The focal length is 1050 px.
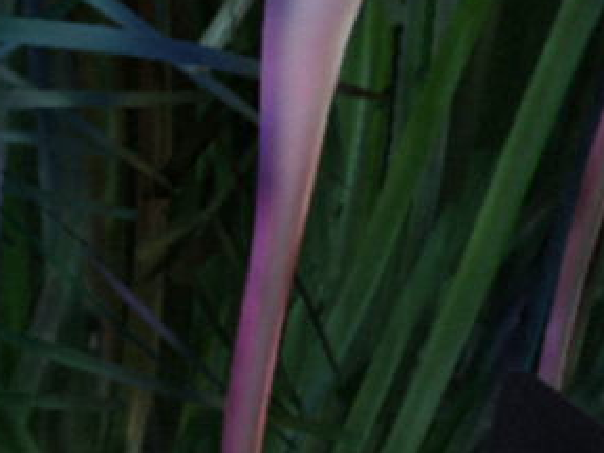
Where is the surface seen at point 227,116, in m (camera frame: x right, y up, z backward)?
(-0.012, 0.017, -0.164)

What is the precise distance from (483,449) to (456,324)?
4.3cm

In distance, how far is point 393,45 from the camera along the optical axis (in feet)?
0.589

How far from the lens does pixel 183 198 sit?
0.581 feet

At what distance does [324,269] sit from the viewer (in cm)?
18.1

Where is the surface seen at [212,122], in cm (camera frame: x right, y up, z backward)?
(-1.4, 1.6, -16.5)

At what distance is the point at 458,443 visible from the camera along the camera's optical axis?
20.4 centimetres

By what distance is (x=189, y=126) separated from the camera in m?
0.172

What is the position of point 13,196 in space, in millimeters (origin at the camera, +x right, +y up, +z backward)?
(-50, 5, -179)

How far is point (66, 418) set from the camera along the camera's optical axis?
0.618ft

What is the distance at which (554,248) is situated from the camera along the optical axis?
192 mm

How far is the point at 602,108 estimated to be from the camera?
0.587 feet

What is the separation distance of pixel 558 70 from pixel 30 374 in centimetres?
10.1

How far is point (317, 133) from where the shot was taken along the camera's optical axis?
0.148 meters

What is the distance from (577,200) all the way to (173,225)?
0.225ft

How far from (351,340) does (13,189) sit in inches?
2.56
